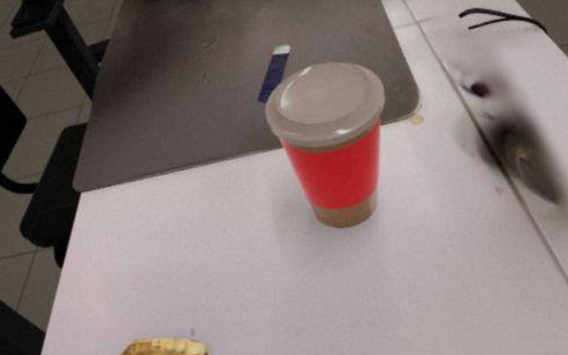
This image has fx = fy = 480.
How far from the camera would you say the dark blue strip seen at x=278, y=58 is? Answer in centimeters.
I'd say 61.2 centimeters.

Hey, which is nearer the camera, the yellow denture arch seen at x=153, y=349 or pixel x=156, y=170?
The yellow denture arch seen at x=153, y=349, I think.

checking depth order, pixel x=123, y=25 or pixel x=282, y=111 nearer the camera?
Pixel x=282, y=111 is closest.

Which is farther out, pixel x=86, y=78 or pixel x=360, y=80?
Pixel x=86, y=78 is further.

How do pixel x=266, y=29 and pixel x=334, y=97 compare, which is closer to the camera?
Pixel x=334, y=97 is nearer.

